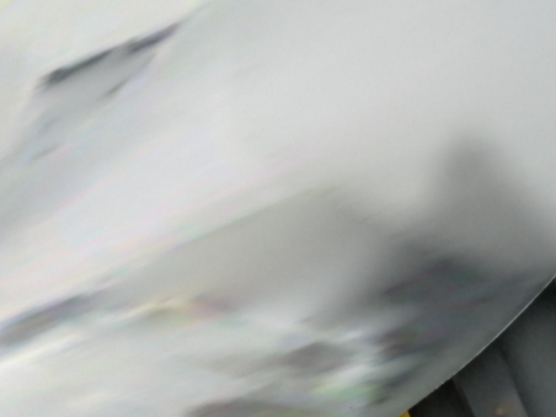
Distance between the spot at column 245, row 240 and the spot at column 260, row 381 please
(in mm) 28 millimetres
What depth does the camera see the spot at column 395, row 15 at? (in mm) 763 millimetres
What's the depth to the spot at column 260, row 381? (in mm) 734 millimetres
Let me know the depth of the spot at column 245, row 240. (in mm) 736 millimetres
Compute the depth of the spot at column 151, row 411 in camera coordinates. (in mm) 724 millimetres
